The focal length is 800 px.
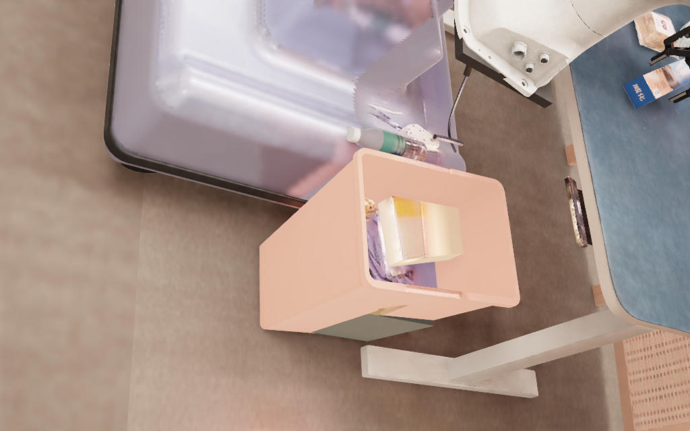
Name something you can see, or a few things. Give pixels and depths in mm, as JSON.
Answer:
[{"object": "pink crate", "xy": [325, 285], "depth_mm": 1492}, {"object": "bottle", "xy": [418, 153], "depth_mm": 1555}]

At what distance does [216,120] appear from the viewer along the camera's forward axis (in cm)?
138.8

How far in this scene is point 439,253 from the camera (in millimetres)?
1634

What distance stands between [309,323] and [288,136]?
438 millimetres

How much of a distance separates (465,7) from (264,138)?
1.405ft

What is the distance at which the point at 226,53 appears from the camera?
4.682 feet

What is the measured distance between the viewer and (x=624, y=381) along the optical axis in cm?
231.5

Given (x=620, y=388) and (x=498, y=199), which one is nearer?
(x=498, y=199)

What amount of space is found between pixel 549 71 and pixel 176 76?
1.994 ft

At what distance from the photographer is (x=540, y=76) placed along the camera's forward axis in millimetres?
1281

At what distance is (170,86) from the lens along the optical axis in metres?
1.330

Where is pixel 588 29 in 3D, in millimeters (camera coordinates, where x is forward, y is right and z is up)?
(1202, 366, 279)

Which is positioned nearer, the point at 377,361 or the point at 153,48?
the point at 153,48

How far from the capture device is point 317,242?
1552 millimetres

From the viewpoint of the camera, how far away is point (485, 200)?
171.2 centimetres

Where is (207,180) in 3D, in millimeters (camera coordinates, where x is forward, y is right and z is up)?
(1568, -270, 68)

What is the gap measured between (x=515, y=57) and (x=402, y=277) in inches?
21.46

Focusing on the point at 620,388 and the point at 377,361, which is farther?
the point at 620,388
